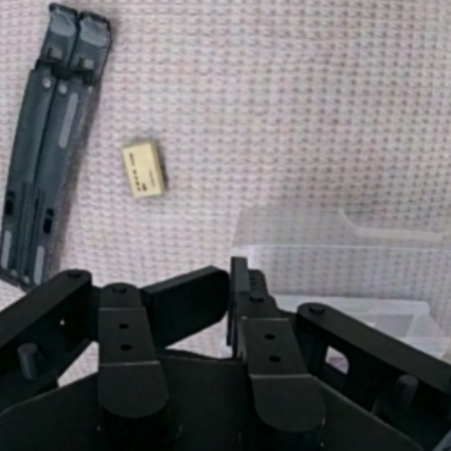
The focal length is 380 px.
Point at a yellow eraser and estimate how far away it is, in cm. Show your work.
Position in the image: (144, 166)
Opposite edges: (137, 142), (149, 195)
Apparent span = √((149 - 137)² + (195 - 142)²) = 54 px
Real span ≈ 4.4 cm
Distance = focal length · real span / apparent span = 380 · 4.4 / 54 = 31.0 cm
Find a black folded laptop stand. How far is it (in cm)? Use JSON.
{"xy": [41, 152], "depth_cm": 28.8}
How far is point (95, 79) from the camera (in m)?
0.278
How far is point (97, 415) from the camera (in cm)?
5.8
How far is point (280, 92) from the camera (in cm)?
28.6
